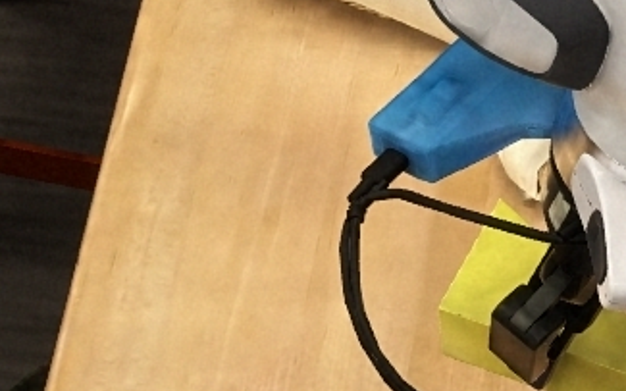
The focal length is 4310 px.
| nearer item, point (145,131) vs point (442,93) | Point (442,93) |
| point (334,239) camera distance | 2.3 m |
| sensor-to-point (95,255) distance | 2.3 m |
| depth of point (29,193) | 3.6 m |
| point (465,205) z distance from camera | 2.3 m |
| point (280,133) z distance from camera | 2.3 m |
